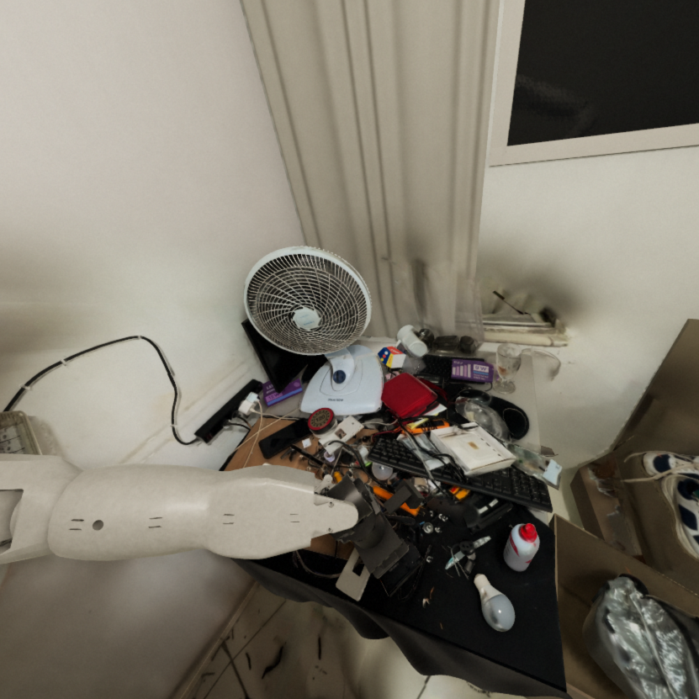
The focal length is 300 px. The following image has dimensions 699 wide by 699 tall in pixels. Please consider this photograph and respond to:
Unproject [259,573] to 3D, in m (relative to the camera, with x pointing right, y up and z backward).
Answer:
(-0.207, -0.546, -0.726)

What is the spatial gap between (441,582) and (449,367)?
649 millimetres

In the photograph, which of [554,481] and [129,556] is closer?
[129,556]

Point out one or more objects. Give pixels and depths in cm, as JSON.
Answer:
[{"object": "brown cardboard sheet", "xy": [297, 463], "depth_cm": 85.7}, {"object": "black keyboard", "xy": [513, 479], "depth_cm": 65.5}, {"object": "white rectangular tray", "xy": [478, 446], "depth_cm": 75.0}, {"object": "white desk fan", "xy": [312, 312], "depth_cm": 75.6}, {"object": "red zip case", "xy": [394, 395], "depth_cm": 90.4}]

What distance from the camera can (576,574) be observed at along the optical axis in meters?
0.97

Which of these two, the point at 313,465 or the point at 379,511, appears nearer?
the point at 379,511

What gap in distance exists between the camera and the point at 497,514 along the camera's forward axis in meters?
0.64

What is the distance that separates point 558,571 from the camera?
3.388 feet

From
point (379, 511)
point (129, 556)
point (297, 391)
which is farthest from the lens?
point (297, 391)

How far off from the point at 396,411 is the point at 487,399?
0.954ft

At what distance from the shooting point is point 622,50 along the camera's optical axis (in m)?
0.60

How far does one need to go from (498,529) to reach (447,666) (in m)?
0.30

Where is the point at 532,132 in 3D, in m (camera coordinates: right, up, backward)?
(0.470, 0.542, -0.728)

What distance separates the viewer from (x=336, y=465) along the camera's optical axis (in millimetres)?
808

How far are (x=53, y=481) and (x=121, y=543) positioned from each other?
0.365 ft

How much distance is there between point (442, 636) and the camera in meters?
0.51

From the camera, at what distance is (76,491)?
0.35m

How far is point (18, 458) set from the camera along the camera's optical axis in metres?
0.39
